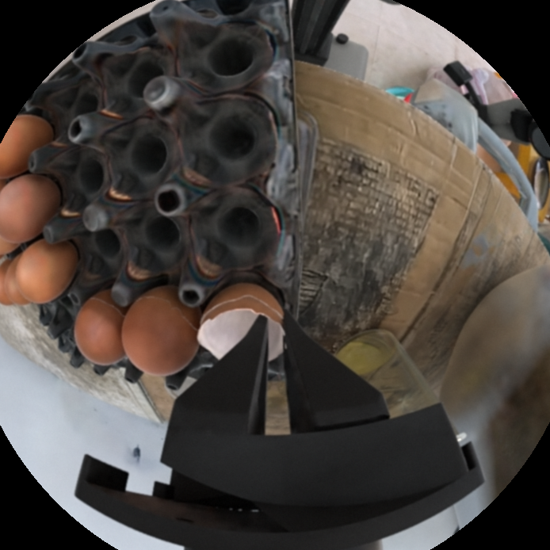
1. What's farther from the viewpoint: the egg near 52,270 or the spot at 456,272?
spot at 456,272
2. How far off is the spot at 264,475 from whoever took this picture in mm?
28
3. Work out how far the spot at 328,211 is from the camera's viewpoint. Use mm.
137
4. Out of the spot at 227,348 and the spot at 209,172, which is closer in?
spot at 209,172
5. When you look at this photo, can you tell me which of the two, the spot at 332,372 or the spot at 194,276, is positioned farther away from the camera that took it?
spot at 194,276
